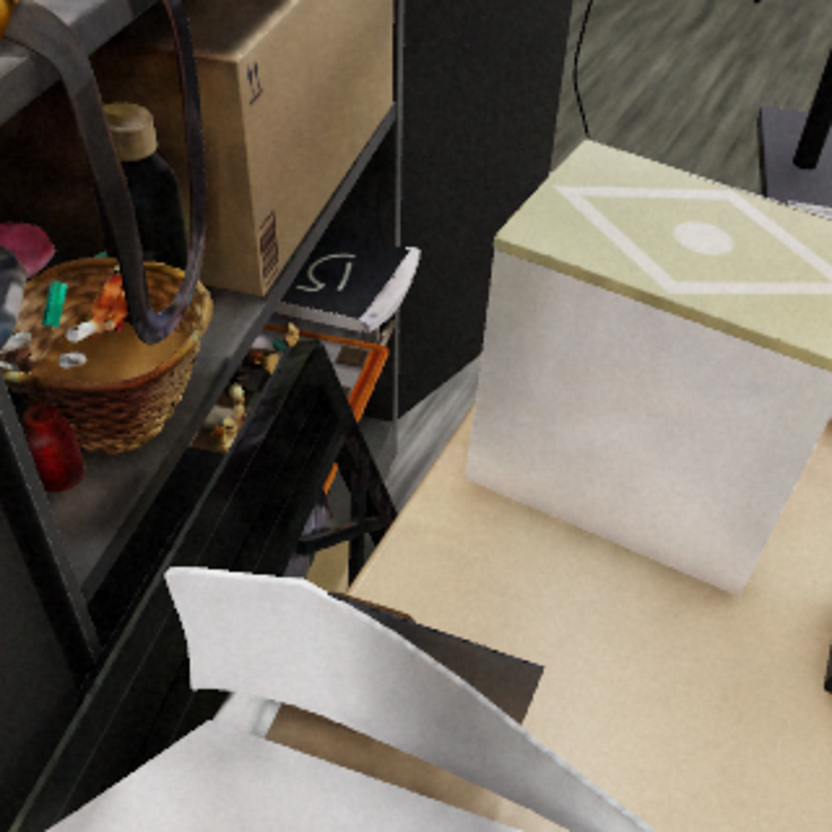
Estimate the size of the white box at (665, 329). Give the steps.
Actual size ≈ 18.5 cm
Opposite edges: (597, 535), (715, 182)
Apparent size = sqrt((715 - 597)^2 + (535 - 182)^2) = 372 px
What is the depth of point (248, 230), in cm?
97.2
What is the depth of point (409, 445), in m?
1.939
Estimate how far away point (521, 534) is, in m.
0.507
